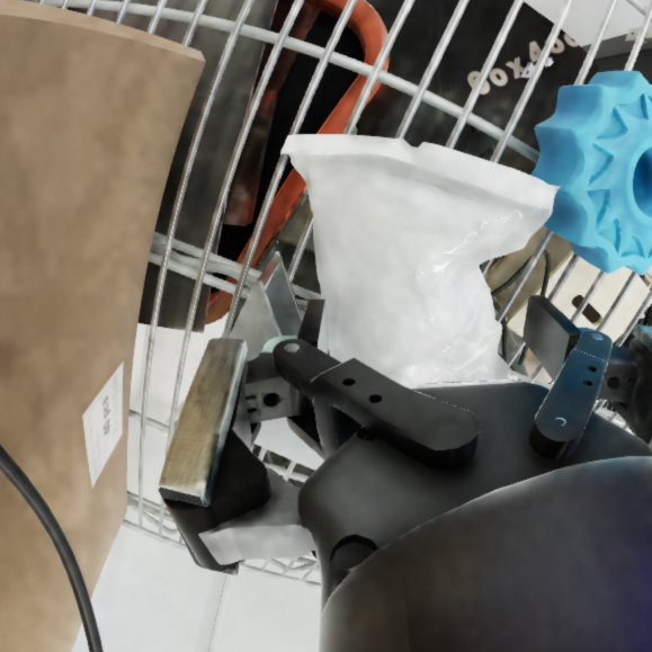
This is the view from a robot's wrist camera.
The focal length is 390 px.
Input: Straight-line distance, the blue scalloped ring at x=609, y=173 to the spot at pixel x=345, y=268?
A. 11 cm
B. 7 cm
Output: A.
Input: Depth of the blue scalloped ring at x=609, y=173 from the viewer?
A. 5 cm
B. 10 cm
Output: B.
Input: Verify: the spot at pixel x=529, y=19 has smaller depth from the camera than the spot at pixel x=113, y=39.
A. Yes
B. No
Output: B.
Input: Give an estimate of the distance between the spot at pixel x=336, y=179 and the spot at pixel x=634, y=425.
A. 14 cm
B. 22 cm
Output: A.
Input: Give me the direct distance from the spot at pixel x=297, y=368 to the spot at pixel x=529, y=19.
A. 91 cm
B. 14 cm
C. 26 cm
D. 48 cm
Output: D.
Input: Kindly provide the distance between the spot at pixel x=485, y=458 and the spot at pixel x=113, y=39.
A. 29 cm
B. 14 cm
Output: B.
